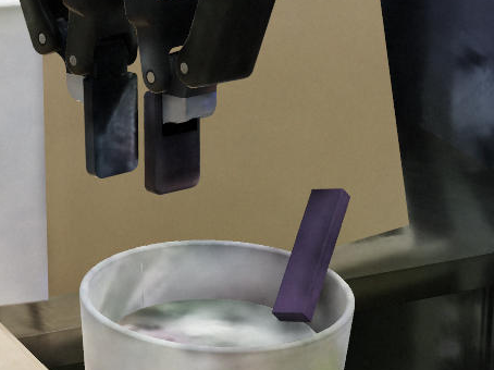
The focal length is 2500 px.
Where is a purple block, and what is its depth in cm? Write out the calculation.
Pixel: (332, 206)
Edges: (290, 321), (332, 188)
Apparent size = sqrt((332 - 290)^2 + (321 - 188)^2) = 139 px
True size ≈ 5.5 cm
Depth = focal length * true size / apparent size = 2500 * 5.5 / 139 = 98.9 cm
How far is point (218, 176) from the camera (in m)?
1.785
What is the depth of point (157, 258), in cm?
95.5
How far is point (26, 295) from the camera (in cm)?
119.8
